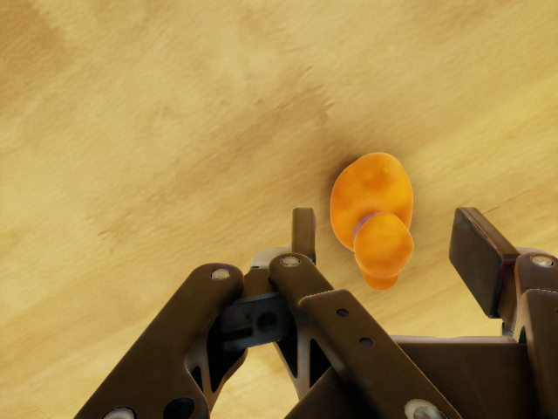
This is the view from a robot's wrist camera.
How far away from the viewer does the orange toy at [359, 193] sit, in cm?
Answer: Maybe 19 cm.
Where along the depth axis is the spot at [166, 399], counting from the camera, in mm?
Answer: About 77 mm.
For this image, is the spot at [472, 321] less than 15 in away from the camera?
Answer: Yes
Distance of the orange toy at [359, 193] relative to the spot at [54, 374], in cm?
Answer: 21 cm or so.
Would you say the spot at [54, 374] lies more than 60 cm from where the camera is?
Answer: No
